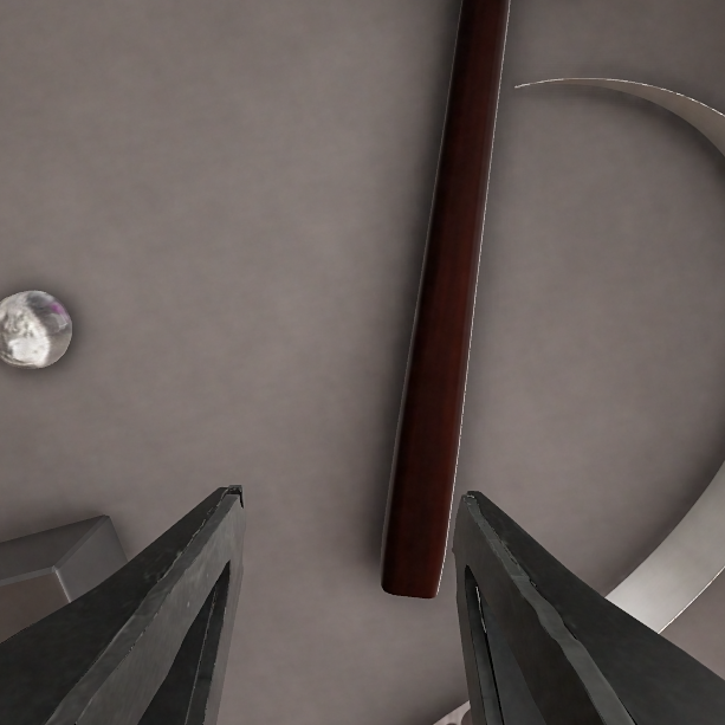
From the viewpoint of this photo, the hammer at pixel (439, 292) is 0.146m away.
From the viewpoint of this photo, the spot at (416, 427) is 0.154m away.
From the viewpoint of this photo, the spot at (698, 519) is 0.174m away.
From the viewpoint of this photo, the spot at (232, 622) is 0.090m away.
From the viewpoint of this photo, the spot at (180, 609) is 0.062m away.
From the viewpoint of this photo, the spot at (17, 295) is 0.156m away.
